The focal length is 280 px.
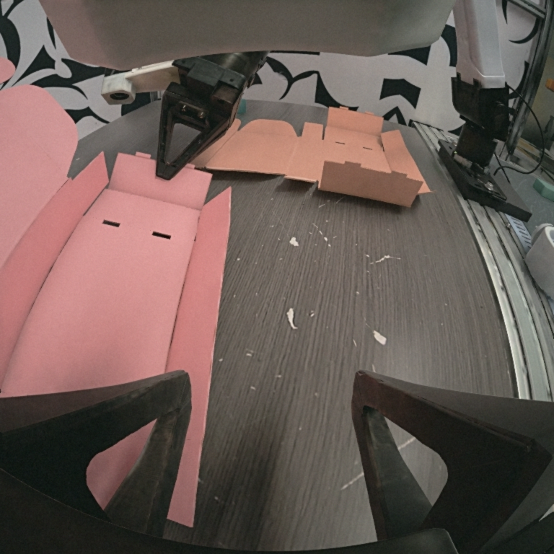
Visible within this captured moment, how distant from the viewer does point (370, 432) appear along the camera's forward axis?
0.07 meters

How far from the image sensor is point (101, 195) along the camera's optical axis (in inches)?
8.11

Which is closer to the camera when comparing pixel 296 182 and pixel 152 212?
pixel 152 212

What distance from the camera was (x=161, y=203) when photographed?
0.747 ft

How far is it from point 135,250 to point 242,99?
17.44 inches

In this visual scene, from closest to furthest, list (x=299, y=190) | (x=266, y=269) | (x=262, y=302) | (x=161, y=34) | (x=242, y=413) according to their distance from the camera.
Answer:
(x=161, y=34) → (x=242, y=413) → (x=262, y=302) → (x=266, y=269) → (x=299, y=190)

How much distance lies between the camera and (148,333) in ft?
0.51

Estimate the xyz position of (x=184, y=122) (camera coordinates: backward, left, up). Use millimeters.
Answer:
(-227, 89, 148)

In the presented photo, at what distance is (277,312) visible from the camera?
18.3cm

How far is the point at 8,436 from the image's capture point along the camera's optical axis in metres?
0.02

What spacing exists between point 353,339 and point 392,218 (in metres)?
0.15

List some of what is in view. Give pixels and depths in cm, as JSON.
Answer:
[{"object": "orange unfolded cardboard box", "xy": [291, 154], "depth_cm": 35.1}]

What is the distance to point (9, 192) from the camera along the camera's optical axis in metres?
0.11

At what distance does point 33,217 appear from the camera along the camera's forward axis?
124mm

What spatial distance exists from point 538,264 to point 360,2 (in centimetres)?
34.3

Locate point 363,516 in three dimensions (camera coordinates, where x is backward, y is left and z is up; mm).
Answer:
(-99, -44, -122)

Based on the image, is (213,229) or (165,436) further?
(213,229)

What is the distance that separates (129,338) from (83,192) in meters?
0.13
